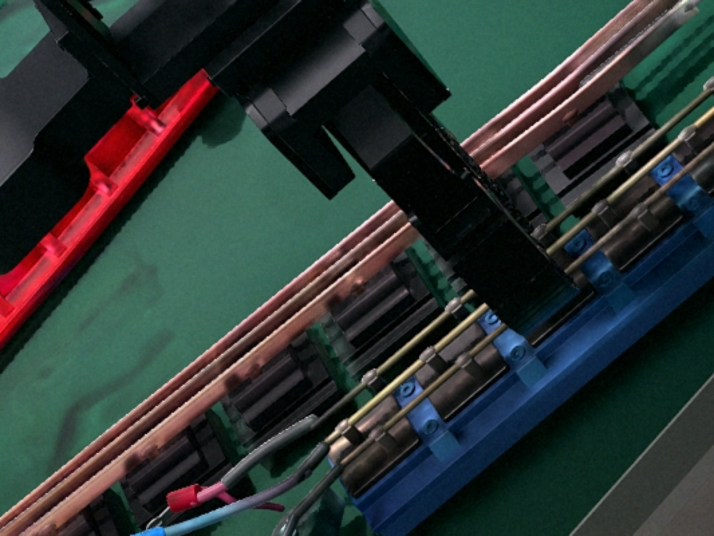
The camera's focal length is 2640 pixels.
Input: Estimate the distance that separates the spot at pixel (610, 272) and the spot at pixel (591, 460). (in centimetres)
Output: 6.9
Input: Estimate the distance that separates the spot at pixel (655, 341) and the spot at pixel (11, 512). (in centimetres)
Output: 27.9
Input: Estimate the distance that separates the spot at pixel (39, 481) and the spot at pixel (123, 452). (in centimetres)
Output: 8.7
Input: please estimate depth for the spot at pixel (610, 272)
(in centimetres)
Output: 96.6
